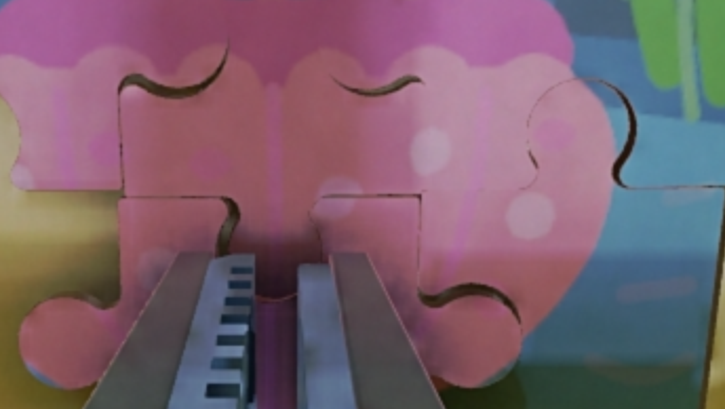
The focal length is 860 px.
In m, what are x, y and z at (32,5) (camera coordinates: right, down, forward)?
(-0.031, -0.019, 0.078)

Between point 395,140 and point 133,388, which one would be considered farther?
point 395,140

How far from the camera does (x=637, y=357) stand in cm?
9.1

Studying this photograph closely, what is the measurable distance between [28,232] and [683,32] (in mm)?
67

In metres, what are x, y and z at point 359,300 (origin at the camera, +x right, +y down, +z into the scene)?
(0.000, 0.008, 0.068)

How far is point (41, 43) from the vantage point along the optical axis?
79mm

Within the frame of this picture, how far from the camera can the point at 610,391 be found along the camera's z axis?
0.301 feet

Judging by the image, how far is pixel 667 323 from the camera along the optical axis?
91mm

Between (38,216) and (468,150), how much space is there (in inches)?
1.72

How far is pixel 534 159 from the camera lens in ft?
0.280

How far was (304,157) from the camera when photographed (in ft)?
0.274

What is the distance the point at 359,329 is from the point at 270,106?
29 mm

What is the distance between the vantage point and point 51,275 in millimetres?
87

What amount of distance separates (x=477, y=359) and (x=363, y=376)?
37 millimetres

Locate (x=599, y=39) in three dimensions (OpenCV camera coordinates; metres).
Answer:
(0.022, -0.015, 0.083)

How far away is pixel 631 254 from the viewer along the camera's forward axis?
0.290 ft

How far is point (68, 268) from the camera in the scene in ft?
0.285
